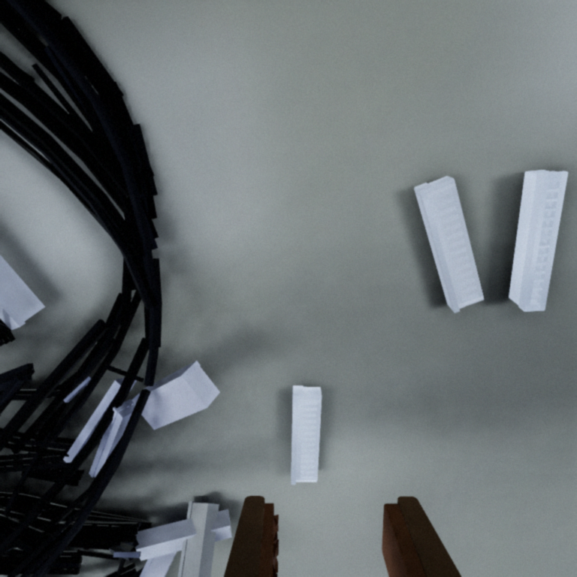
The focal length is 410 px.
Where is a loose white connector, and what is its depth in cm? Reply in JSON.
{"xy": [445, 199], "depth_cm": 8.8}
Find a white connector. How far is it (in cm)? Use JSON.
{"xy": [301, 404], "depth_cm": 10.8}
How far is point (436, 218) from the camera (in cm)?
9.0
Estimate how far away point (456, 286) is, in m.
0.096
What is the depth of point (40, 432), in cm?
10.6
